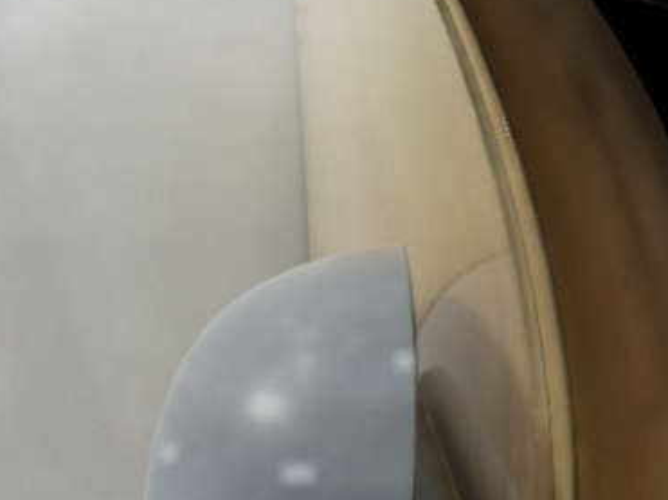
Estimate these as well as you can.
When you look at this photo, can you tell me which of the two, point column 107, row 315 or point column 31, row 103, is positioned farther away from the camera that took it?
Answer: point column 31, row 103
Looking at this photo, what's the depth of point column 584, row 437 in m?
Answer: 0.101
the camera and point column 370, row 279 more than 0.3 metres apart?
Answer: nope
